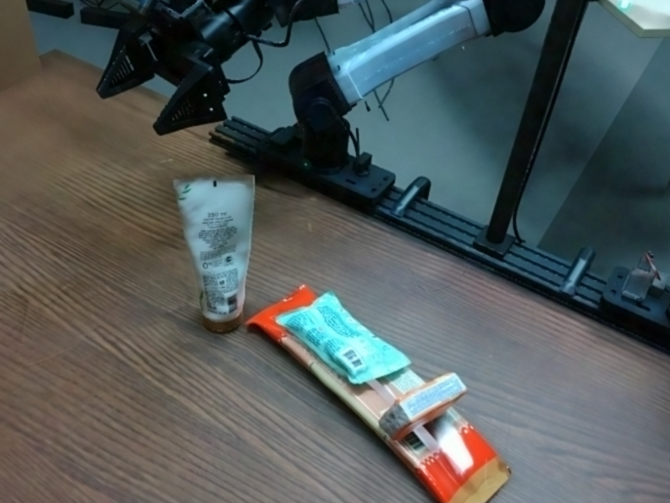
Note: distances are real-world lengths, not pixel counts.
The straight-line distance between the point at x=642, y=476 and the point at x=554, y=400 is 10.6 cm.
The point at x=192, y=176 lies at roughly 95.0 cm from the camera.
Looking through the camera, the white tube seen at x=212, y=232 is about 65.1 cm away.
Relative to the camera, the point at x=372, y=206 is deeper than the green wet wipes packet seen at x=343, y=331 by 20.2 cm.
